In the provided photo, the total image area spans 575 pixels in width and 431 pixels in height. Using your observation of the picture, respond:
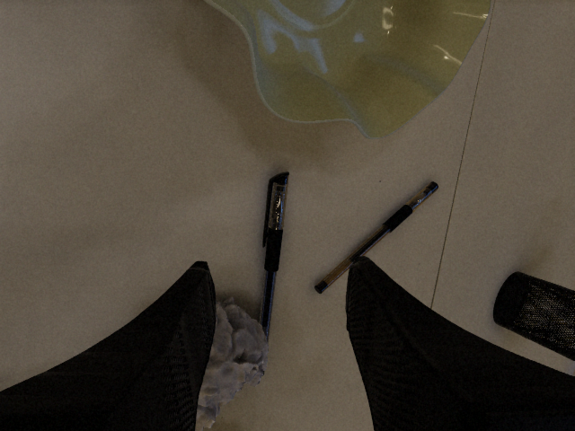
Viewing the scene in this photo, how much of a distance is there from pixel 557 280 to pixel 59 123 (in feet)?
2.343

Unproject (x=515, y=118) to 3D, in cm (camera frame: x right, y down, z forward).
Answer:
(24.9, -10.6, 40.4)

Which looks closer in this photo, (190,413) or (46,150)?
(190,413)

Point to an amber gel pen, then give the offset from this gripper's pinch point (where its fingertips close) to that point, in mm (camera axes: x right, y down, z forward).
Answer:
(374, 240), offset (74, -1, 187)

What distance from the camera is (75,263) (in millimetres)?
189

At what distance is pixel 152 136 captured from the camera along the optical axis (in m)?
0.195

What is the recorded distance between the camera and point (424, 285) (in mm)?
383

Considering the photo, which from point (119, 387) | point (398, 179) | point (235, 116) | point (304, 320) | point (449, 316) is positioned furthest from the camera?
point (449, 316)

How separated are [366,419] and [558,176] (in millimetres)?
411

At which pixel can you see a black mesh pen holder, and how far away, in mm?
(502, 302), 481 mm

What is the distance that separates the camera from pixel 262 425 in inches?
11.70

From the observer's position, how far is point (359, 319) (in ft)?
0.334

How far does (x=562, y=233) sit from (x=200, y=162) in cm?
59.3

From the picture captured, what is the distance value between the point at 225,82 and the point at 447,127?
0.734ft

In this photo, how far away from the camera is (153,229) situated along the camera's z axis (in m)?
0.208

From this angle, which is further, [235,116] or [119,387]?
[235,116]

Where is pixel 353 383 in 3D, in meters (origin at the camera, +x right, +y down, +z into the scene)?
(0.063, 0.162, 0.354)

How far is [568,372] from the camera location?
2.555 ft

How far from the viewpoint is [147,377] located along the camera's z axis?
2.38 inches
